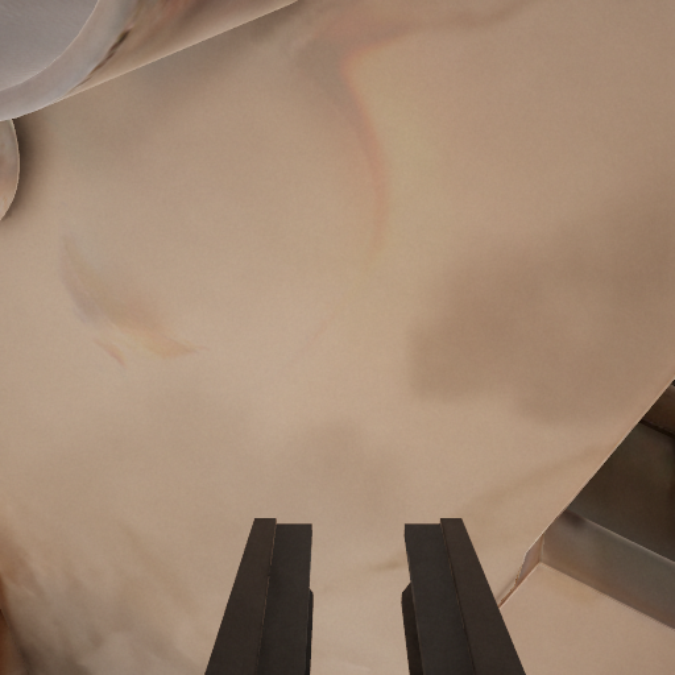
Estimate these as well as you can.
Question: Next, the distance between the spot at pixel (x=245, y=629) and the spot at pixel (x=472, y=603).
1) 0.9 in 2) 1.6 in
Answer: 2

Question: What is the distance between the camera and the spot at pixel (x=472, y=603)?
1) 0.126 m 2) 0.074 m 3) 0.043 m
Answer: 1

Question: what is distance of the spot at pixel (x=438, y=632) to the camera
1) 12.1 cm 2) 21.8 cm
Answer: 1

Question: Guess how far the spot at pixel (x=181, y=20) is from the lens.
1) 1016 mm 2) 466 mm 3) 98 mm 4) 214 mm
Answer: 3

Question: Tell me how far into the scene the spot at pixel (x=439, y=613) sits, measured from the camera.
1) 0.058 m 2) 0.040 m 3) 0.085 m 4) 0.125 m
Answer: 4

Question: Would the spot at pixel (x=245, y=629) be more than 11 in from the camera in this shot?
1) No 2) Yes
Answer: 1

